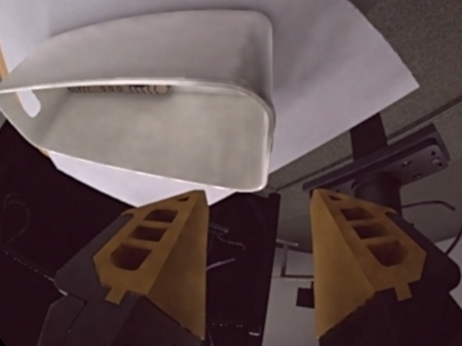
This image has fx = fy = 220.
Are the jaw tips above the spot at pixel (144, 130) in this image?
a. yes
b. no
b.
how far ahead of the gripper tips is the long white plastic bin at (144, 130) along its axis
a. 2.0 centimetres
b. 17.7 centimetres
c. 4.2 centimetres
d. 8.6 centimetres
d.
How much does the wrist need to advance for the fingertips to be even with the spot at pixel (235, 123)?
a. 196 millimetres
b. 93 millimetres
b.
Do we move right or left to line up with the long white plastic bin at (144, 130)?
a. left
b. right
a.
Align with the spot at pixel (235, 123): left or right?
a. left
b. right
a.
